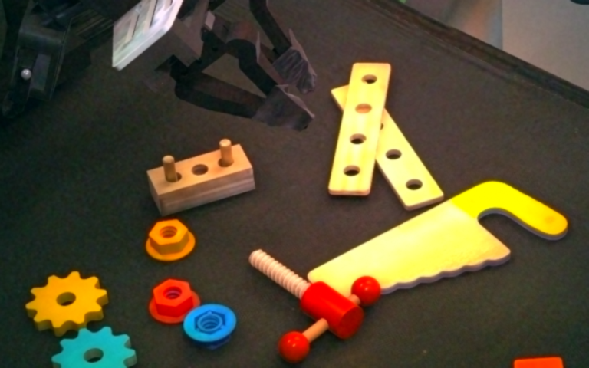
1. Depth to the toy saw at 406,252, please. Answer in a sentence.
The toy saw at 406,252 is at a depth of 1.22 meters.
2. How far off is the spot at pixel 38,215 from whoever took this picture? Answer in a sentence.
Relative to the camera, the spot at pixel 38,215 sits at a depth of 1.30 meters.
3. Distance of the yellow gear at 43,309 from the lens? Answer in a sentence.
The camera sees the yellow gear at 43,309 at a depth of 1.21 meters.
4. i need the depth for the clamp at 331,313
Answer in a sentence.
Relative to the camera, the clamp at 331,313 sits at a depth of 1.16 meters.
5. In the actual world, the wooden block at 166,187 is how far from the wooden strip at 366,157? Answer in a sentence.
The wooden block at 166,187 and the wooden strip at 366,157 are 0.15 meters apart.
